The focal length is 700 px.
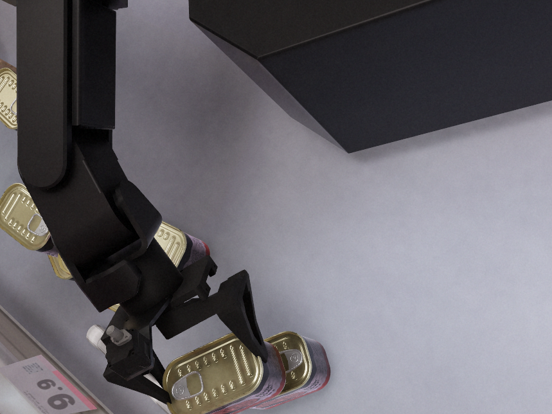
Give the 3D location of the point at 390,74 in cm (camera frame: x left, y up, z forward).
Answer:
(-9.6, 11.1, 58.8)

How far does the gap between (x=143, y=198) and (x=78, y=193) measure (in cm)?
5.8

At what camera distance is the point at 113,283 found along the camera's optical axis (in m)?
0.561

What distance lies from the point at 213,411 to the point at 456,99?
14.02 inches

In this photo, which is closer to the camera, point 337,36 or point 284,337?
point 337,36

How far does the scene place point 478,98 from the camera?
638 millimetres

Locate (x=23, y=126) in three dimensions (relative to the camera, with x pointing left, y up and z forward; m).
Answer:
(0.197, 0.063, 0.547)

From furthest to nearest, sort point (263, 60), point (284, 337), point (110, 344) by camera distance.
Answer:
point (284, 337) > point (263, 60) > point (110, 344)

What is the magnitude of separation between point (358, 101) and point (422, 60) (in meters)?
0.076

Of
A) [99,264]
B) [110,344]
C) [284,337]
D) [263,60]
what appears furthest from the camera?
[284,337]

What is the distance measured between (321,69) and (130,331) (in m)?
0.257

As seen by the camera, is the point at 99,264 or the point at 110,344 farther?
the point at 99,264

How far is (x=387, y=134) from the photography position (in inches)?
27.33

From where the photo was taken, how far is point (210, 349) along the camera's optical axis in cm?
62.9

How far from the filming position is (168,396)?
628mm

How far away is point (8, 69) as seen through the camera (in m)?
0.892

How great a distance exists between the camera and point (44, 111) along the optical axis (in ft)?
1.779

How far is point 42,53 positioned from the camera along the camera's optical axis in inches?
21.25

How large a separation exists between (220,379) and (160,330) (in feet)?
0.259

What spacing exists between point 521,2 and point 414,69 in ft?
0.339

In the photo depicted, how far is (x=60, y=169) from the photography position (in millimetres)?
542

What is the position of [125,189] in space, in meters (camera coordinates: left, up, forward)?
(0.121, 0.014, 0.565)

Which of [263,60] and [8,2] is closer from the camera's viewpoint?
[263,60]
